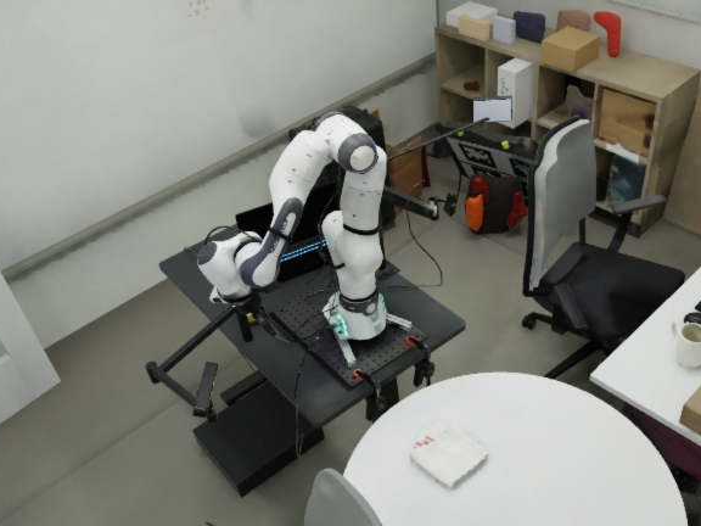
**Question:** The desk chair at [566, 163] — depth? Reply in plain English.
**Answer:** The desk chair at [566, 163] lies at roughly 2.77 m from the camera.

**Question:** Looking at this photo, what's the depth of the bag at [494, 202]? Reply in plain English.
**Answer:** In this image, the depth of the bag at [494, 202] is roughly 3.79 m.

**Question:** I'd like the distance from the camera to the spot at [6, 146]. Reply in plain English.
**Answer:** The camera sees the spot at [6, 146] at a depth of 3.14 m.

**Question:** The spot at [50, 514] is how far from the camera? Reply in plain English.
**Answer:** The z-distance from the camera to the spot at [50, 514] is 2.95 m.

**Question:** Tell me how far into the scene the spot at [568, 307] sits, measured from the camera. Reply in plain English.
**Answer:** The spot at [568, 307] is at a depth of 2.60 m.

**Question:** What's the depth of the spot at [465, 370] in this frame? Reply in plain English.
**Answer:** Along the camera's viewing axis, the spot at [465, 370] is 3.25 m out.

